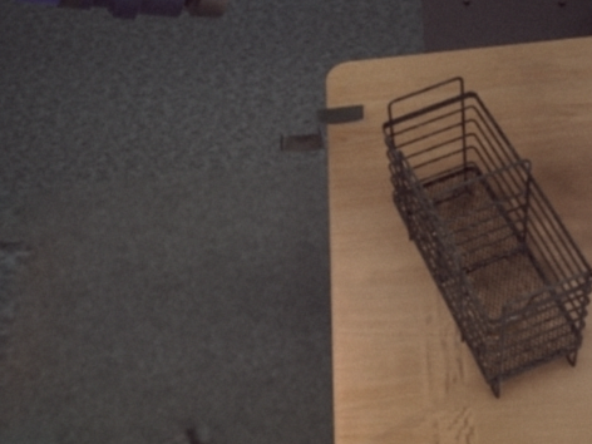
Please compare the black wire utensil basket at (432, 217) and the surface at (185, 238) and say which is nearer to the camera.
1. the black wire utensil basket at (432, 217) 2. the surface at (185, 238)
1. the black wire utensil basket at (432, 217)
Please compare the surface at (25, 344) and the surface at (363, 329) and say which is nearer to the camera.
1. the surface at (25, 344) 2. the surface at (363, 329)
2. the surface at (363, 329)
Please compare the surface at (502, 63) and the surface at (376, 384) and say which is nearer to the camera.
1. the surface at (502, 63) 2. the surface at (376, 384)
2. the surface at (376, 384)
